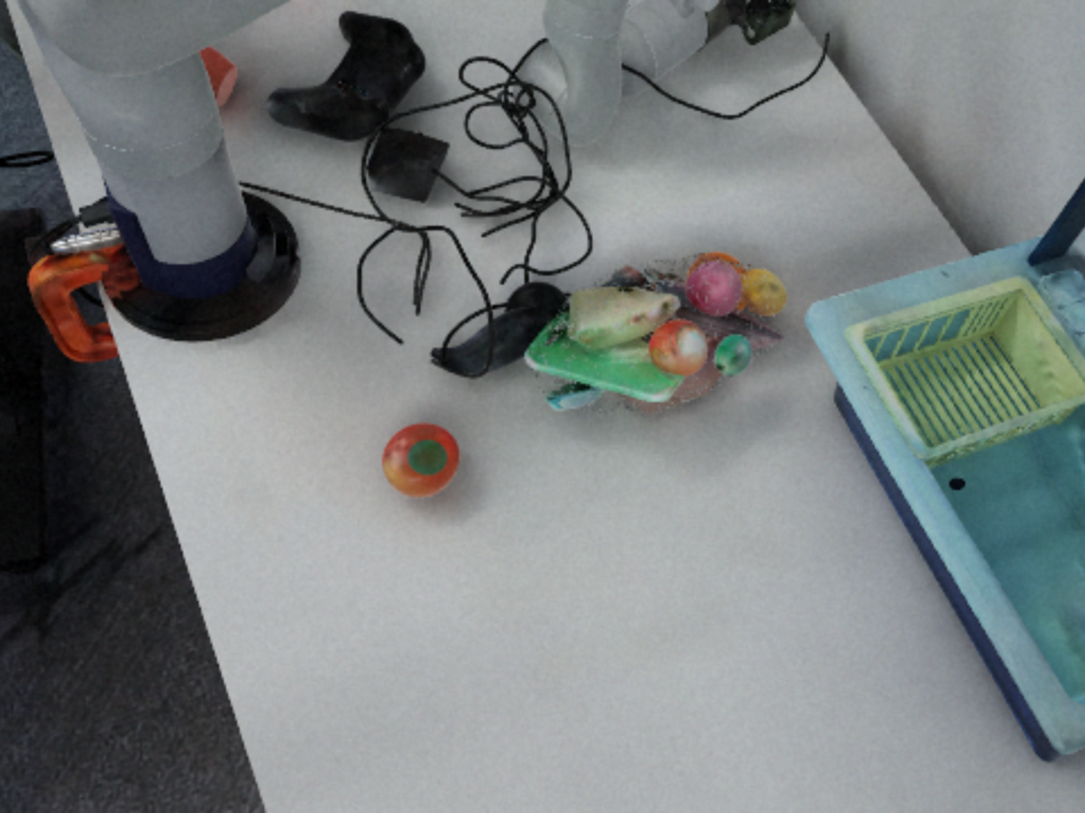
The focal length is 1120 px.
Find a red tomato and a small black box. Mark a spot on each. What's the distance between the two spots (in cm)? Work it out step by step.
Red tomato: at (412, 470), depth ≈ 85.6 cm
Small black box: at (392, 163), depth ≈ 99.8 cm
Gap across the image ≈ 27.1 cm
Depth gap = 99.8 − 85.6 = 14.2 cm
Total distance = √(gap across the image² + depth gap²) = √(27.1² + 14.2²) = 30.6 cm
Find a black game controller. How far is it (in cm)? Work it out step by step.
Location: (362, 84)
Edge pixels: (307, 131), (402, 24)
Size in pixels = √((402 − 307)² + (131 − 24)²) = 143 px
Actual size ≈ 14.1 cm
Distance = focal length × actual size ÷ size in pixels = 1120 × 14.1 ÷ 143 = 110.4 cm
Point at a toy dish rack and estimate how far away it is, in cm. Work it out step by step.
Location: (1056, 385)
Edge pixels: (951, 296), (1003, 442)
Size in pixels = √((1003 − 951)² + (442 − 296)²) = 155 px
Actual size ≈ 13.1 cm
Distance = focal length × actual size ÷ size in pixels = 1120 × 13.1 ÷ 155 = 94.7 cm
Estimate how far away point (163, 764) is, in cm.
144.6
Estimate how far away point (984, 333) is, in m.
1.00
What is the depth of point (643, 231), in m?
1.06
